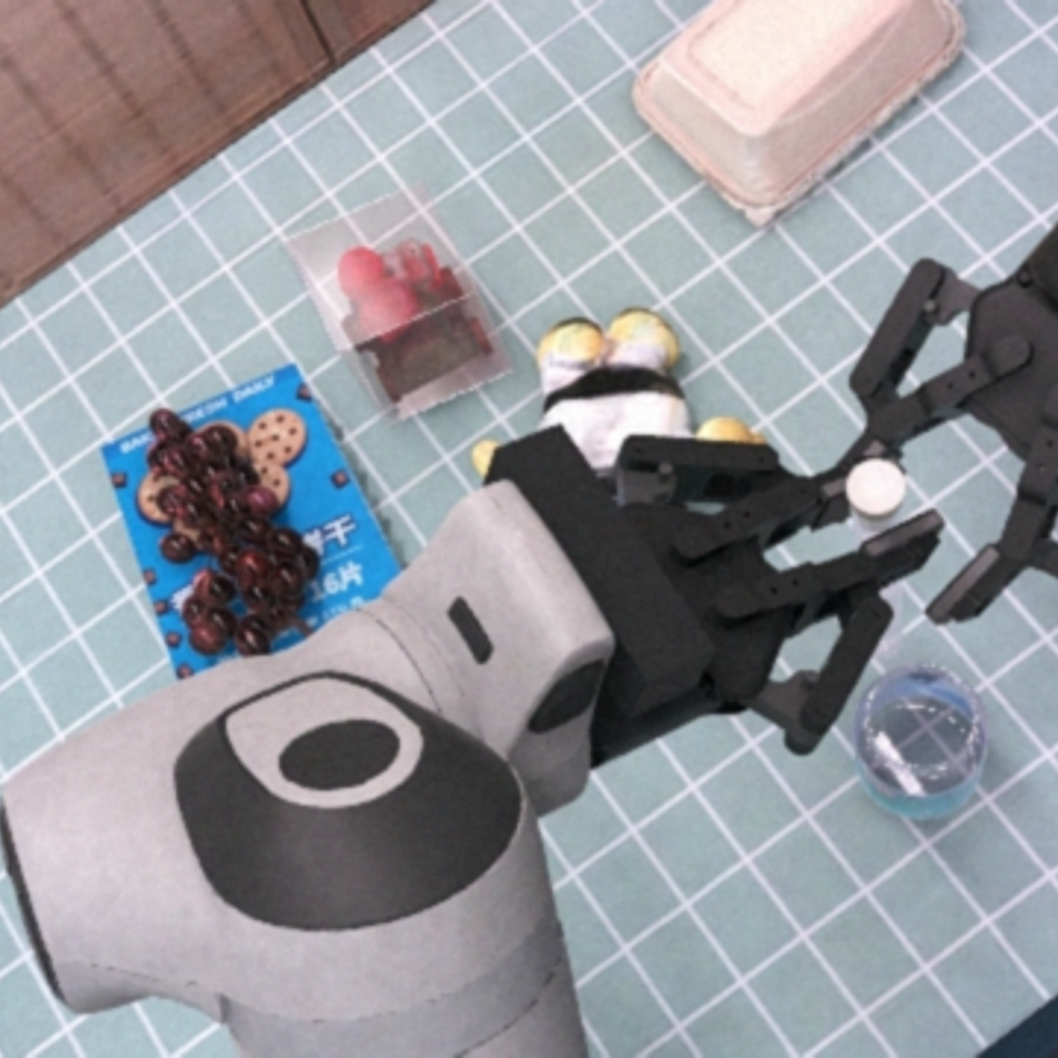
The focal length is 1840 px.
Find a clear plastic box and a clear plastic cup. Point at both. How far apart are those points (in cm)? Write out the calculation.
Clear plastic box: at (386, 268), depth ~ 99.7 cm
Clear plastic cup: at (918, 715), depth ~ 96.4 cm
Offset in the image plane ~ 36.8 cm
Depth offset = 99.7 - 96.4 = 3.3 cm
Distance = sqrt(offset in the image plane**2 + depth offset**2) = sqrt(36.8**2 + 3.3**2) = 36.9 cm
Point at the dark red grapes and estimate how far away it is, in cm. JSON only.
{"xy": [207, 509], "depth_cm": 99.4}
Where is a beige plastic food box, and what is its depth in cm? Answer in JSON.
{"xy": [771, 86], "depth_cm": 104.6}
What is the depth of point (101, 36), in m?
1.593
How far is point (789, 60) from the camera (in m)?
1.049
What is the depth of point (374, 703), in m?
0.506
